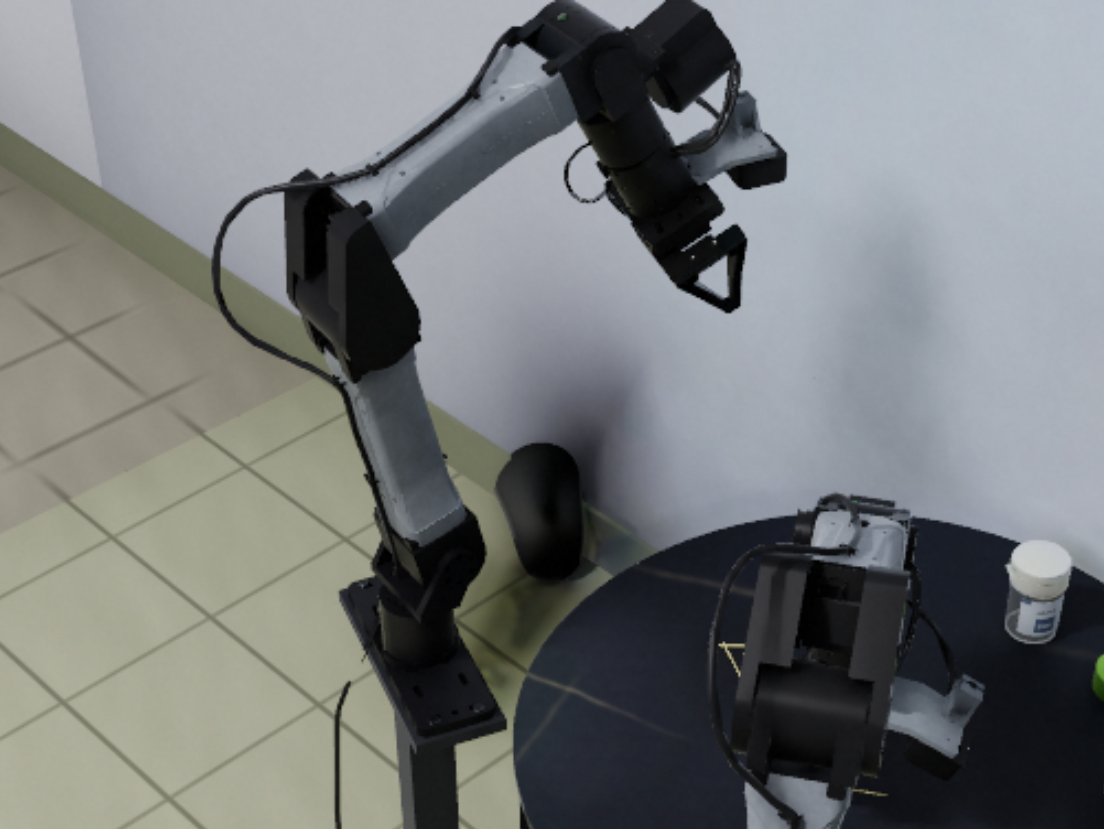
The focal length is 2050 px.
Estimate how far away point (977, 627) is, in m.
1.809
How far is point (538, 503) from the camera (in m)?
2.341
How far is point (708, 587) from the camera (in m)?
1.852
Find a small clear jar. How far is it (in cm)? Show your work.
Pixel: (1032, 618)
Opposite edges: (1007, 612), (1059, 620)
Size in the image = √((1059 - 1007)² + (620 - 612)²) = 53 px
Actual size ≈ 4.5 cm
Distance = focal length × actual size / size in the image = 2050 × 4.5 / 53 = 174.1 cm
